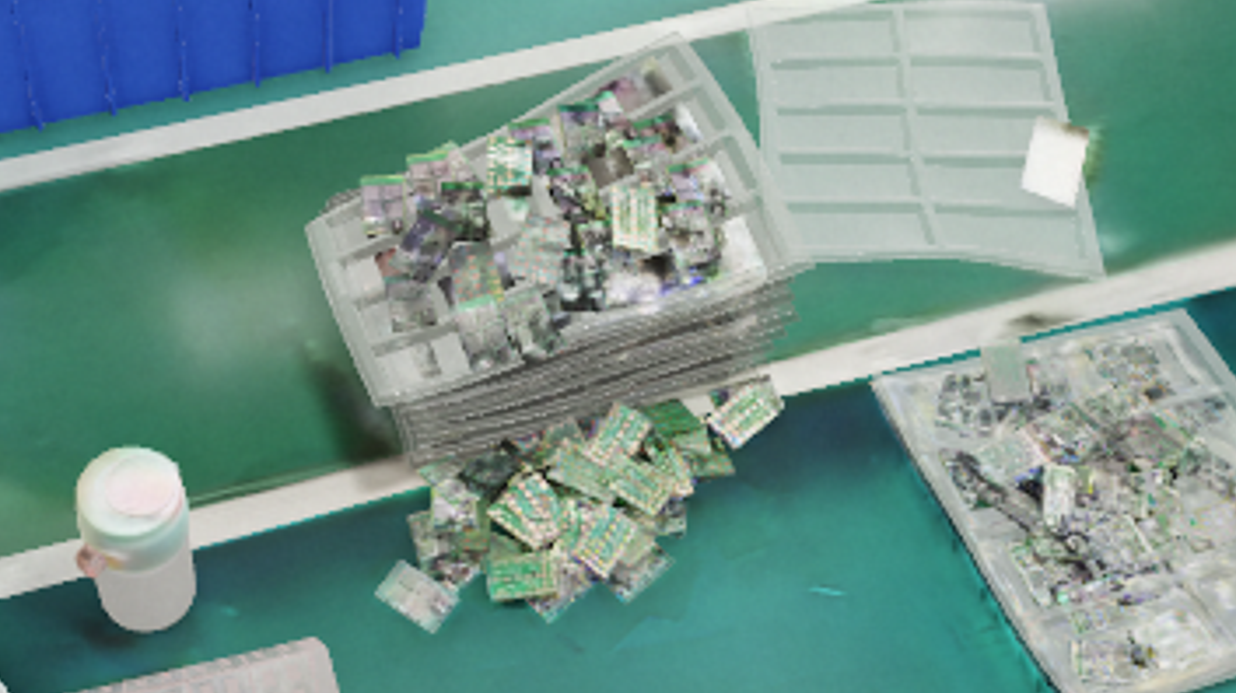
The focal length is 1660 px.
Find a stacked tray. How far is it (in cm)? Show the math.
Pixel: (558, 218)
Endpoints: (343, 337), (754, 143)
Apparent size = √((754 − 343)² + (337 − 143)²) = 454 px
Actual size ≈ 42.5 cm
Distance from the camera = focal length × actual size / apparent size = 1660 × 42.5 / 454 = 155.4 cm
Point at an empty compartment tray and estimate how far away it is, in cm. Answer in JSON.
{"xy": [947, 141], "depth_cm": 179.8}
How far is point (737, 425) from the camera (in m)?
1.585
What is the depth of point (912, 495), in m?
1.556
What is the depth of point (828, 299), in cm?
168.3
